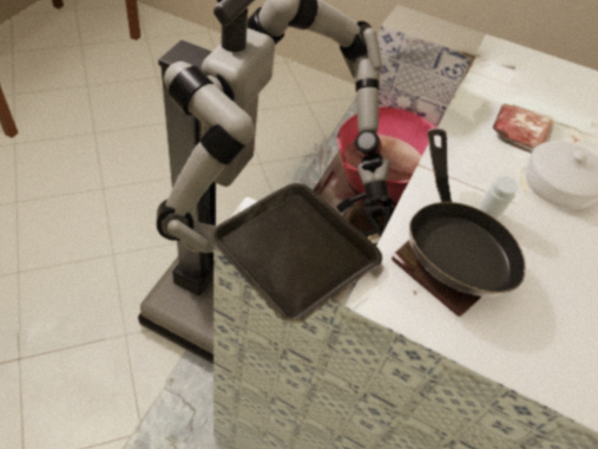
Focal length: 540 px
What's the z-distance of the black frying pan near (444, 239) from the camera? Use a full sentence.
Answer:
Measured from the camera, the black frying pan near (444, 239) is 1.050 m away.
Would the jar near (490, 207) be more than 0.5 m from the camera in this shot? Answer yes or no.
Answer:
Yes.
Guess how far the point at (579, 45) is from the lens. Use a full sentence.
Answer:
Looking through the camera, the point at (579, 45) is about 2.688 m away.
Depth of the point at (569, 145) from the viewer? Use a full sentence.
Answer:
The distance from the camera to the point at (569, 145) is 1.228 m.
what is the distance from camera to the round lidded dish near (545, 192) minus the distance to the dark baking tray near (319, 256)
Use a full sentence.
Answer:
From the viewpoint, the round lidded dish near (545, 192) is farther than the dark baking tray near (319, 256) by approximately 0.156 m.
Tell me the distance from the camera to the point at (467, 36). Use a full sentence.
Answer:
Measured from the camera, the point at (467, 36) is 1.603 m away.
What's the z-distance of the point at (380, 20) from the camera? Use a full sentence.
Answer:
From the look of it, the point at (380, 20) is 3.029 m from the camera.
Compare the depth of the point at (225, 151) and the point at (519, 272); which is closer to the camera? Use a full sentence.
Answer:
The point at (225, 151) and the point at (519, 272) differ in depth, and the closer of them is the point at (519, 272).
